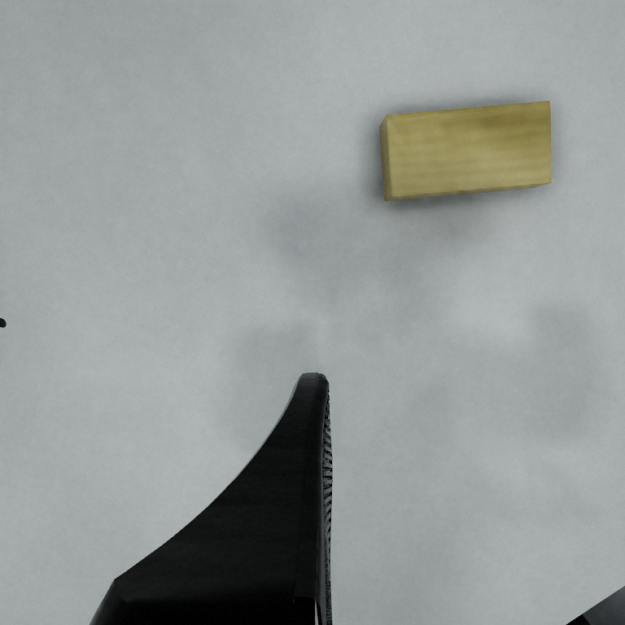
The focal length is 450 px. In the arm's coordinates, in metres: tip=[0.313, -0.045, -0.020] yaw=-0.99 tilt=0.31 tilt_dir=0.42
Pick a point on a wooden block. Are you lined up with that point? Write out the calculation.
Wooden block: pixel (482, 142)
Where the gripper would land: (423, 338)
Error right in the image ≈ 0.020 m
Error up in the image ≈ 0.072 m
Image right, in the arm's axes = (cos(yaw), sin(yaw)) = (cos(-0.99), sin(-0.99)) = (0.549, -0.836)
Image up, in the arm's axes = (-sin(yaw), cos(yaw)) = (0.836, 0.549)
Move = error right × image right + error up × image up = 0.020 × (0.549, -0.836) + 0.072 × (0.836, 0.549) = (0.071, 0.023) m
Goal = tip + move = (0.313, -0.045) + (0.071, 0.023) = (0.384, -0.022) m
Length of the move = √(0.071² + 0.023²) = 0.075 m
Lined up (within 0.02 m)? 0.075 ≥ 0.02, so no
